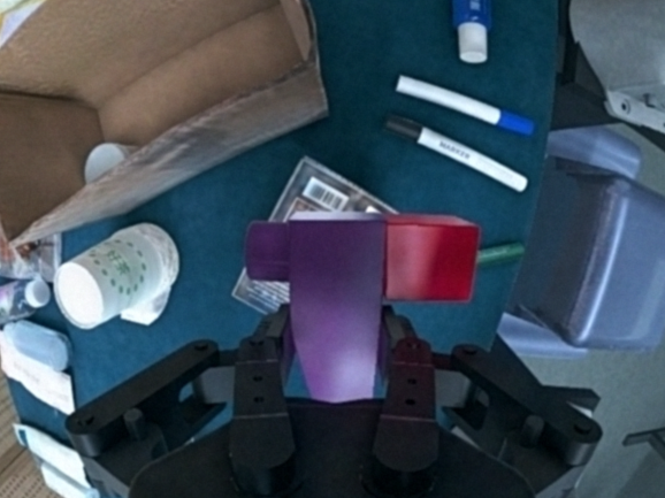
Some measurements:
Q1. Relative to the gripper's current aim, how far over and up or down is the white marker at [464, 155]? Give it in inches.
A1. right by 4.4 inches, up by 3.5 inches

Q2. How far must the jaws travel forward to reach the level of the clear bottle at [9, 304]? Give it in inches.
A2. approximately 4.9 inches

Q3. Measure how far the brown cardboard box at [195, 5] sits above or below the gripper's centerline in the wrist view. Give it in inches.
A3. up by 8.4 inches

Q4. Is the clear bottle at [9, 304] positioned to the left or right of the gripper in this frame?
A4. left

